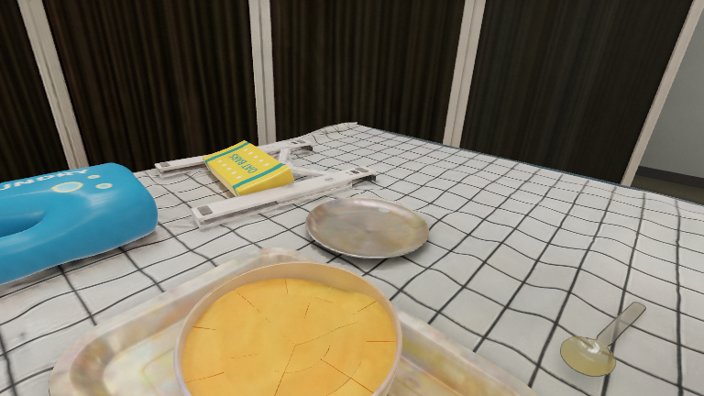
How far would I have to move to get from the spoon at [595, 350] to the blue laundry bottle at [43, 211] in a straight line? (in mm) Spell it out.

Four hundred fifty-four millimetres.

What is the Euclidean distance between the white folding stand at [246, 207] and the round plate at [376, 232]? (in mm) Spell it out.

One hundred fifty-six millimetres.

camera distance: the white folding stand at [246, 207] less than the spoon at [595, 350]? True or false?

False.

If I'm looking through this camera, how far away is the blue laundry bottle at [43, 211]? (in mm) Spell it out.

Two hundred ninety-seven millimetres.

Which one is more distant from the lens: the surface at [611, 132] or the surface at [611, 253]?

The surface at [611, 132].

